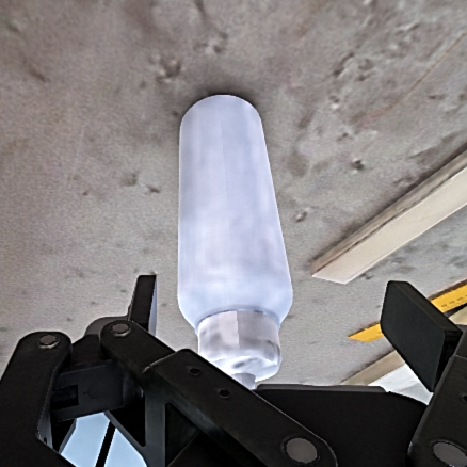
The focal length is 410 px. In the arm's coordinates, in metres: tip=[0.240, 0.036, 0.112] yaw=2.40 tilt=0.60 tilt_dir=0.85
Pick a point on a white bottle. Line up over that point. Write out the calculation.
White bottle: pixel (244, 206)
Going straight down, the gripper lands at: (236, 86)
Gap right in the picture ≈ -0.004 m
Gap up in the picture ≈ -0.002 m
Picture right, in the arm's axes = (cos(yaw), sin(yaw)) = (cos(2.40), sin(2.40)) = (-0.737, 0.675)
Picture up, in the arm's axes = (-sin(yaw), cos(yaw)) = (-0.675, -0.737)
Move = gap right × picture right + gap up × picture up = -0.004 × (-0.737, 0.675) + (-0.002) × (-0.675, -0.737) = (0.004, -0.001) m
Goal = tip + move = (0.240, 0.036) + (0.004, -0.001) = (0.244, 0.035) m
Distance to move = √(0.004² + (-0.001)²) = 0.004 m
Lined up before moving (within 0.02 m)? 0.004 < 0.02, so yes
